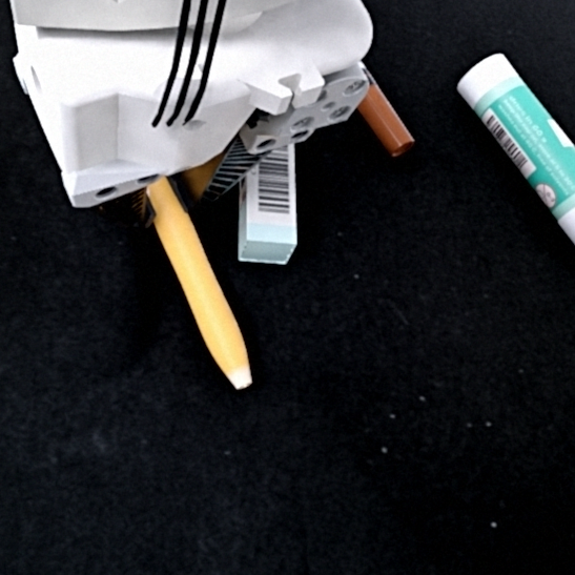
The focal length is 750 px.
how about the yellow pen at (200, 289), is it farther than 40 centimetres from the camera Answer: No.
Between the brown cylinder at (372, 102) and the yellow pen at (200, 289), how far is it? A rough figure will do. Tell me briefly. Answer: 9 centimetres
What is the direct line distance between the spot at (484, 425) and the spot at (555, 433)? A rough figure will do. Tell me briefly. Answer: Roughly 2 centimetres.
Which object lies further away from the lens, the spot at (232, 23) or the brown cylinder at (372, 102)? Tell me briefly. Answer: Farther: the brown cylinder at (372, 102)
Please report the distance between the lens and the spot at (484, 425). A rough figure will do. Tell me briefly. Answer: About 23 centimetres.
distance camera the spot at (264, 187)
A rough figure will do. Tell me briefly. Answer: It's about 23 centimetres away.
